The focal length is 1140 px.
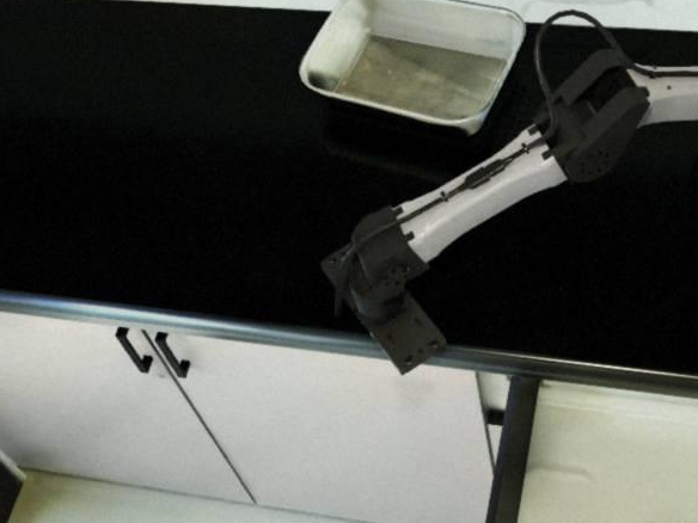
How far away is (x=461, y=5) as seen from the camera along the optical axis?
1.637 meters

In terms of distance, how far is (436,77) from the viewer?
1652 millimetres

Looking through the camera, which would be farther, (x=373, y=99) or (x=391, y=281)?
(x=373, y=99)

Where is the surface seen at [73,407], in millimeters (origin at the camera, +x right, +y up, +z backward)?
(-466, -248, -1961)

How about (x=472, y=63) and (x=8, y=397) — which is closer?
(x=472, y=63)

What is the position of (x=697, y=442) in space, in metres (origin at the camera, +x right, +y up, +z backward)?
(0.462, -0.240, -1.492)

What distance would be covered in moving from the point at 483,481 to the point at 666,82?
80.9 centimetres

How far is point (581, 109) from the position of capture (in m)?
1.278

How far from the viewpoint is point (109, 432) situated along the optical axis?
6.652 ft

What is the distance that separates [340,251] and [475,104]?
310 millimetres

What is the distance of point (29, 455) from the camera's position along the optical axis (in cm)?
224.1

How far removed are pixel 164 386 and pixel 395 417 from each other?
0.370 meters

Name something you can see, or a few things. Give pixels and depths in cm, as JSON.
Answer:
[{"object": "silver rectangular container", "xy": [389, 28], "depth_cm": 171.0}]

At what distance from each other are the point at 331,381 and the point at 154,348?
265 millimetres

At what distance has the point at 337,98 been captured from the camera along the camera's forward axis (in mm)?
1606

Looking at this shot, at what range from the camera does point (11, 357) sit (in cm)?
183.1

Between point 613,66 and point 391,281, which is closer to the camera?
point 613,66

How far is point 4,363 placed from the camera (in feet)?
6.101
